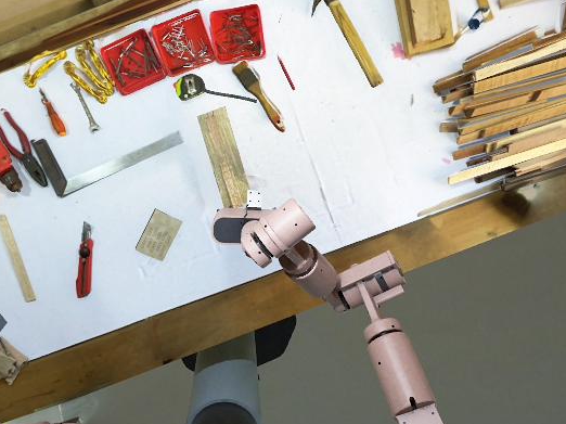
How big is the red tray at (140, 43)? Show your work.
Actual size ≈ 11.7 cm
Edges: (121, 38), (144, 87)
Apparent size = √((144 − 121)² + (87 − 38)²) = 54 px
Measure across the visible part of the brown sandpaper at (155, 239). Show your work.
Actual size ≈ 10.4 cm
Edges: (148, 255), (169, 214)
Apparent size = √((169 − 148)² + (255 − 214)²) = 46 px
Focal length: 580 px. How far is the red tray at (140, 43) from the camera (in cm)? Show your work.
Distance = focal length × actual size ÷ apparent size = 580 × 11.7 ÷ 54 = 125.7 cm
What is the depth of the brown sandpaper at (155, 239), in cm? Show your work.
Distance = focal length × actual size ÷ apparent size = 580 × 10.4 ÷ 46 = 131.1 cm
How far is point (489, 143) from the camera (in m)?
1.308
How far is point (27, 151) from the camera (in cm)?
128.2
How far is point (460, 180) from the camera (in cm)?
131.7
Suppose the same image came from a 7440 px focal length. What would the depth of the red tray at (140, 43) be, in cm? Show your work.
Distance = focal length × actual size ÷ apparent size = 7440 × 11.7 ÷ 54 = 1612.0 cm
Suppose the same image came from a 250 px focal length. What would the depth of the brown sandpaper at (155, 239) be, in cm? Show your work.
Distance = focal length × actual size ÷ apparent size = 250 × 10.4 ÷ 46 = 56.5 cm
